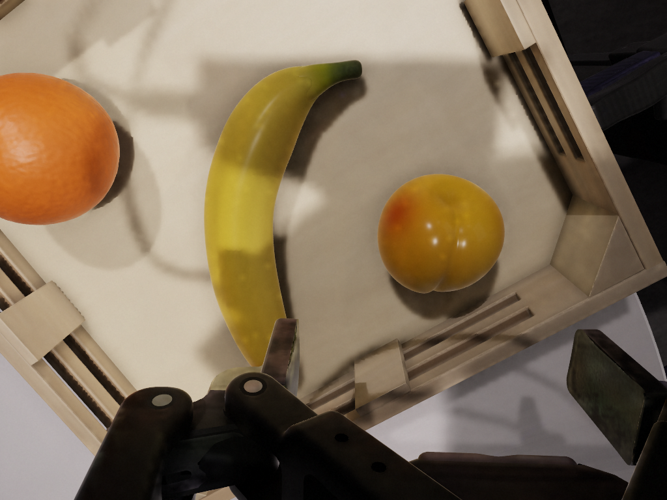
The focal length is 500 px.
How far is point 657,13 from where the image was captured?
91.3cm

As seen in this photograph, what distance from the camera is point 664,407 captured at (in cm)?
10.9

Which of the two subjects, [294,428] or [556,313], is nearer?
[294,428]

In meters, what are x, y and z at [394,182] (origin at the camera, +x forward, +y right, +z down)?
(0.273, 0.033, -0.037)

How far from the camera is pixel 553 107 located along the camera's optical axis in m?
0.231

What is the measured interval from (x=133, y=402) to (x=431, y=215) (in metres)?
0.154

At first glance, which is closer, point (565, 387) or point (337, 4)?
point (337, 4)

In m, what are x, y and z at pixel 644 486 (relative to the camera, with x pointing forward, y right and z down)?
(0.079, 0.049, 0.037)

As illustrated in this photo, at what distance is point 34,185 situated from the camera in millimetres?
212

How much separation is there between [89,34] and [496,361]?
26.2 cm

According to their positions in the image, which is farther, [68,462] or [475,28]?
[68,462]

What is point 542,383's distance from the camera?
312mm

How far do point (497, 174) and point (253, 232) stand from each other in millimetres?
134

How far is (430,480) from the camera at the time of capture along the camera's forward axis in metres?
0.079

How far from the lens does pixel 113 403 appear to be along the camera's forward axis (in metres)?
0.293

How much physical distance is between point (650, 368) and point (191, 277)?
0.284 metres

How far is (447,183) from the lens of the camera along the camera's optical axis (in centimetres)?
23.8

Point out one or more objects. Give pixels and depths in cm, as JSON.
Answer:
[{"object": "yellow banana", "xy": [261, 127], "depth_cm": 23.1}, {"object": "yellow orange fruit", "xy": [438, 228], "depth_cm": 22.1}]
